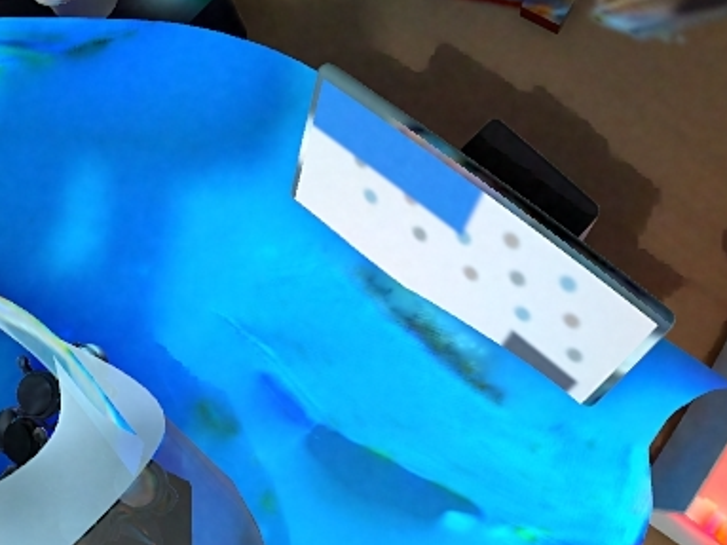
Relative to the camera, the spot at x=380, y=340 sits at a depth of 29.0 cm.
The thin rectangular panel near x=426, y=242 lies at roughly 27.2 cm from the camera.
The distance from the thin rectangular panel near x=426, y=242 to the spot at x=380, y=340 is 4.7 cm.
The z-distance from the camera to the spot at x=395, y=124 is 24.9 cm.
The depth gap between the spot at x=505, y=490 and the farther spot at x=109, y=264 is 7.0 cm.
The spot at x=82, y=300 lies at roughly 33.5 cm from the camera.
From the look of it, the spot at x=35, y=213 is 34.3 cm from the camera.
